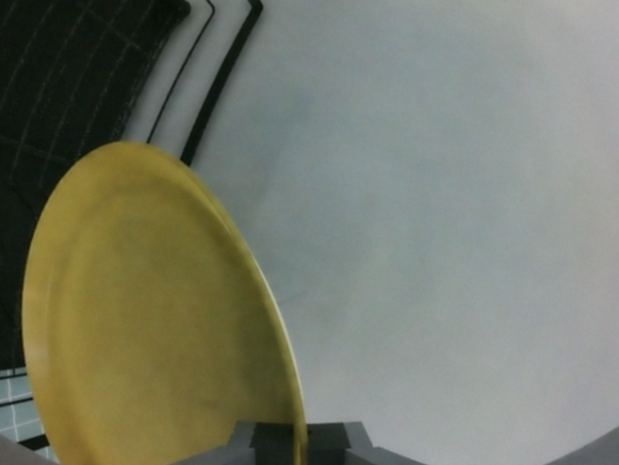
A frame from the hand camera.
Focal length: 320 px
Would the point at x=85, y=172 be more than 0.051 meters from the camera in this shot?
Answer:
Yes.
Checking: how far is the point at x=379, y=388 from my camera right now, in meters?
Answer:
That's 0.192 meters.
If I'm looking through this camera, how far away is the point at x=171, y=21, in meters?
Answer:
Estimated at 0.264 meters.
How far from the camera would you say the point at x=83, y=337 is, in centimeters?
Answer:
Looks like 13.2 centimeters.
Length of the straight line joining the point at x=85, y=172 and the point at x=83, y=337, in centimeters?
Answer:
8.4 centimeters or so.
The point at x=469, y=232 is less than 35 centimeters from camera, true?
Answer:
Yes.
